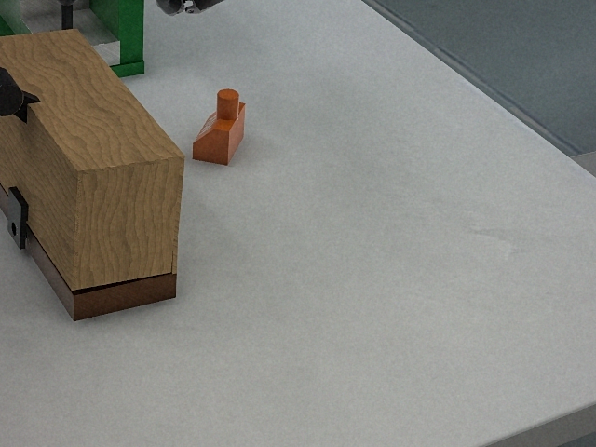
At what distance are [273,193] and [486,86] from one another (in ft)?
5.53

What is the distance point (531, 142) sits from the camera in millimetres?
1112

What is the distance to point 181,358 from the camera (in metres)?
0.89

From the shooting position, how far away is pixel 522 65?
9.013ft

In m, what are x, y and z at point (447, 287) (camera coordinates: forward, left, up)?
(0.959, -0.088, -0.038)

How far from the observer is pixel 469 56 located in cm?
276.3

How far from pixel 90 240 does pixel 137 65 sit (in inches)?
11.62

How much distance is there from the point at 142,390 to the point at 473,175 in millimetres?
312

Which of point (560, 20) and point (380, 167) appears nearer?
point (380, 167)

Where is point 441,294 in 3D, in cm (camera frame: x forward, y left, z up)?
(95.2, -8.4, -4.2)

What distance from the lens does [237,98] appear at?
1050 millimetres

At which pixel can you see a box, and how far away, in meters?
(41, 100), 0.916 meters

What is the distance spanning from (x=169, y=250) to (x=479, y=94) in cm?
34.3

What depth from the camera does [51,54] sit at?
3.171 ft

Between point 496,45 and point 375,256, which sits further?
point 496,45

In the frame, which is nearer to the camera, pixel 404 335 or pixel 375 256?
pixel 404 335

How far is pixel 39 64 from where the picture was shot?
0.95 m

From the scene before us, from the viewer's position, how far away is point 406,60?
1.20 meters

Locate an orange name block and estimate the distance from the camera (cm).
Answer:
(229, 135), 104.7 cm
